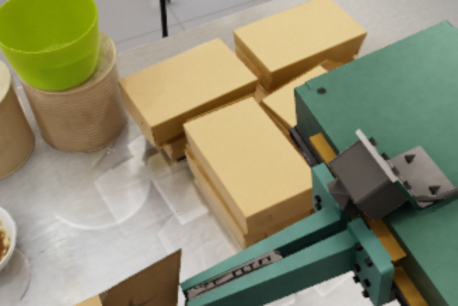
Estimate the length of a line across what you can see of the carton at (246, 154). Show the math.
Real size ≈ 14.7 cm
Endpoints: (218, 110), (288, 217)
Apparent size = √((288 − 218)² + (217 − 110)²) = 128 px
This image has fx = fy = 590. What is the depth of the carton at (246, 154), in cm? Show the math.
Distance = focal length × real size ÷ apparent size = 590 × 14.7 ÷ 128 = 67.8 cm
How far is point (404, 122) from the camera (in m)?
0.270
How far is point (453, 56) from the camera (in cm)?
28.6
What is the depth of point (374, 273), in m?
0.244
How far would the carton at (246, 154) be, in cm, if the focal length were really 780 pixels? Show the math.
Distance = focal length × real size ÷ apparent size = 780 × 14.7 ÷ 128 = 89.6 cm
